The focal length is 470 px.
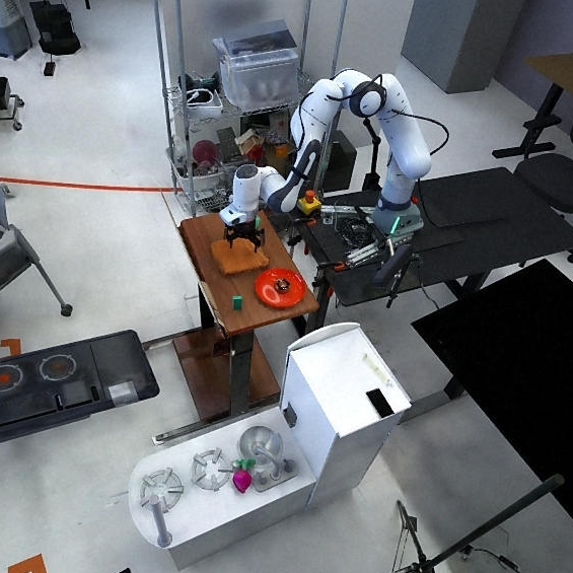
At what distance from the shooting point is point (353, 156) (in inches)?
125.25

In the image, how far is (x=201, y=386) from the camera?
217.3 centimetres

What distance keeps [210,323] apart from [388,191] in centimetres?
112.2

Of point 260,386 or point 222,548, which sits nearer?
point 222,548

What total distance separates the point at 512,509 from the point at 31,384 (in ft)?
5.551

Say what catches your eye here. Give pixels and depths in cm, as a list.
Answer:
- yellow emergency stop box (306, 204): 197.3 cm
- orange plate (299, 286): 171.7 cm
- pink toy beet (241, 484): 147.2 cm

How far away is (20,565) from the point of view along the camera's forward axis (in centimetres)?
167.0

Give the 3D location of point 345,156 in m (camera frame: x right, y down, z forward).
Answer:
(0.390, -0.862, 3.137)

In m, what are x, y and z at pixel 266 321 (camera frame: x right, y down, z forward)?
(-0.070, 0.123, 1.601)

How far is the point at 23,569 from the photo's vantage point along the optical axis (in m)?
1.663

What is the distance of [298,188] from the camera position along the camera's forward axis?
1.505m

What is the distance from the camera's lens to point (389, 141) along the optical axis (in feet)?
5.296

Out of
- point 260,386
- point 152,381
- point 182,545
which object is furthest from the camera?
point 260,386

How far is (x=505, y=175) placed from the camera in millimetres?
2367

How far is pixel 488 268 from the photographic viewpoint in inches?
74.77

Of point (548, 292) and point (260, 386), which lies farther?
point (260, 386)

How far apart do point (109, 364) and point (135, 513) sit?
0.662 meters

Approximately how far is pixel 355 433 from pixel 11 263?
165.3 centimetres
